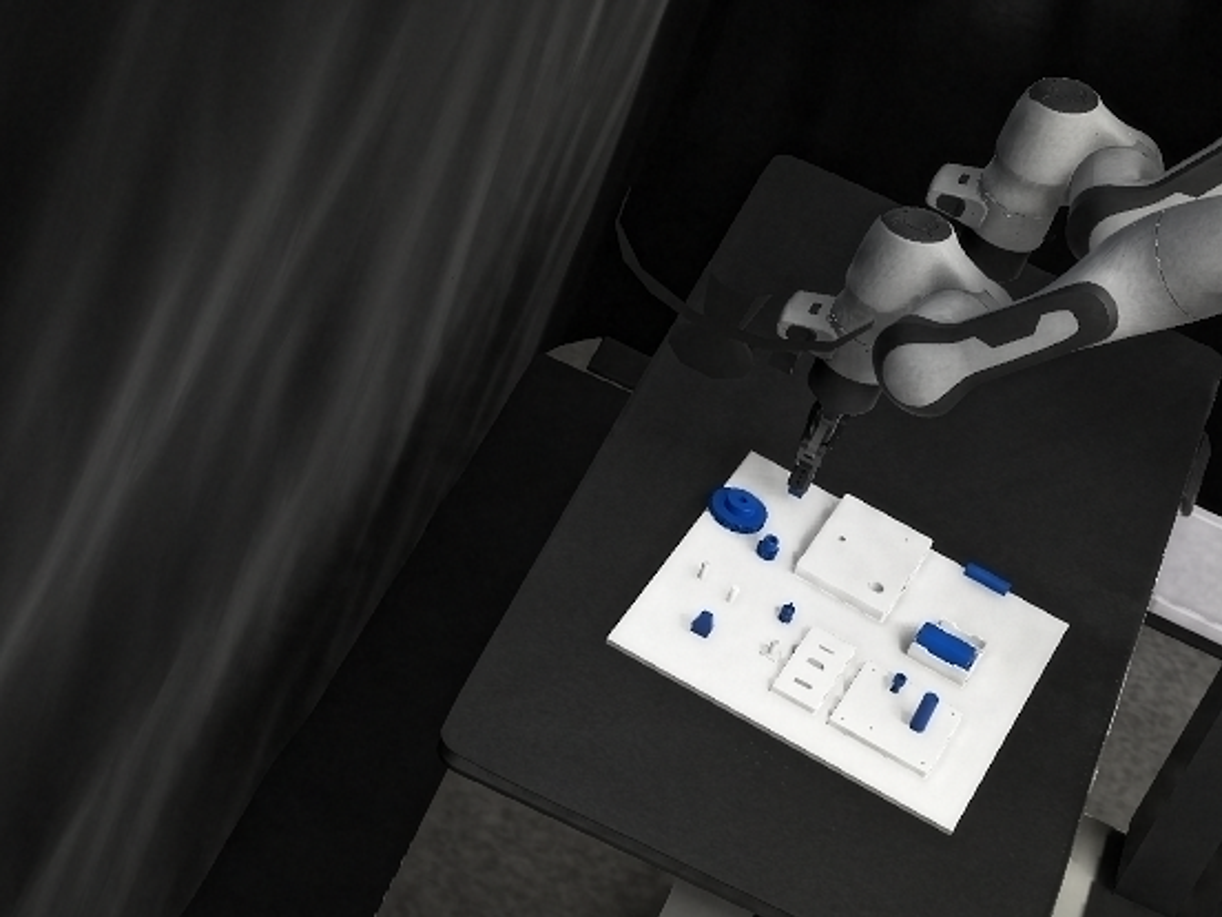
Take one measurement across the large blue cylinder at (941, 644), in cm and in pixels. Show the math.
True size ≈ 6.0 cm
Edge pixels: (921, 633), (973, 661)
Apparent size = √((973 − 921)² + (661 − 633)²) = 59 px
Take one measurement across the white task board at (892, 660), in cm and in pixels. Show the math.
True size ≈ 38.2 cm
Edge pixels: (682, 542), (1011, 727)
Apparent size = √((1011 − 682)² + (727 − 542)²) = 377 px
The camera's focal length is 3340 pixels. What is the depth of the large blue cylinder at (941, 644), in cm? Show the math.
Distance from the camera = focal length × true size / apparent size = 3340 × 6.0 / 59 = 339.7 cm
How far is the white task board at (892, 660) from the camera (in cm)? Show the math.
Distance from the camera = focal length × true size / apparent size = 3340 × 38.2 / 377 = 338.4 cm
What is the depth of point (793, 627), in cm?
336.6
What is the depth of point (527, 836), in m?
4.18
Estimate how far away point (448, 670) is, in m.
4.34
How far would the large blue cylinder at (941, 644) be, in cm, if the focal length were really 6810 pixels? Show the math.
Distance from the camera = focal length × true size / apparent size = 6810 × 6.0 / 59 = 692.5 cm
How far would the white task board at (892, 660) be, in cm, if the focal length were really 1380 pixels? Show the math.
Distance from the camera = focal length × true size / apparent size = 1380 × 38.2 / 377 = 139.8 cm
